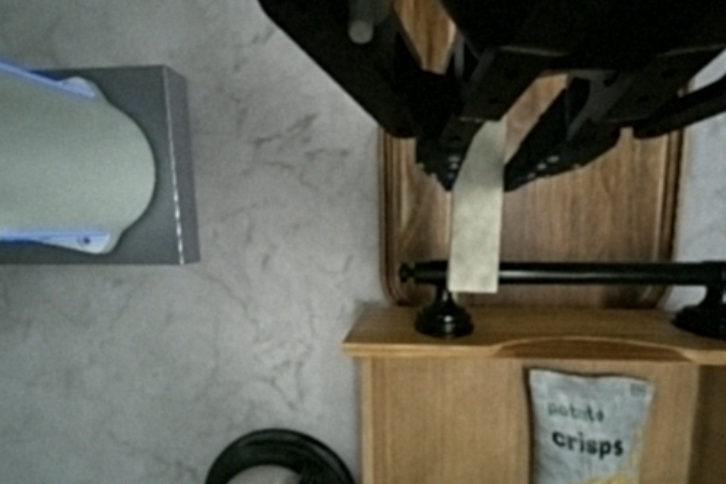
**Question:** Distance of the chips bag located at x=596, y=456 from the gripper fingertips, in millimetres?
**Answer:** 297 mm

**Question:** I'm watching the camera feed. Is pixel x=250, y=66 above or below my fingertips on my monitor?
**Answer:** above

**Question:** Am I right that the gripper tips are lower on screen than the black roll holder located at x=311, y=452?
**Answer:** no

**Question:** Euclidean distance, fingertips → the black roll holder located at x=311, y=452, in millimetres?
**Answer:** 383 mm

